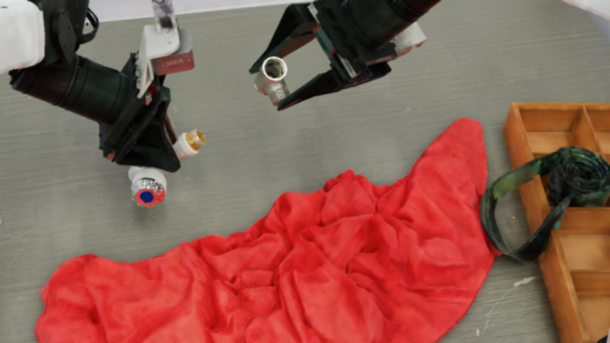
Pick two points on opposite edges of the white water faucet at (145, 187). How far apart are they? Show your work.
Real span ≈ 3.8 cm
Edges: (131, 187), (166, 187)
Span in pixels = 166 − 131 = 35 px
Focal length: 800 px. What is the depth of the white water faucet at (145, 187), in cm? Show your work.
Depth = focal length × real span ÷ span in pixels = 800 × 3.8 ÷ 35 = 86.9 cm
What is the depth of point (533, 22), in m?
1.178
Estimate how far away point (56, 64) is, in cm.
75.5
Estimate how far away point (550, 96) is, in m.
1.074
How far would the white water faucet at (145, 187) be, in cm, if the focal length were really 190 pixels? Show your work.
Depth = focal length × real span ÷ span in pixels = 190 × 3.8 ÷ 35 = 20.6 cm
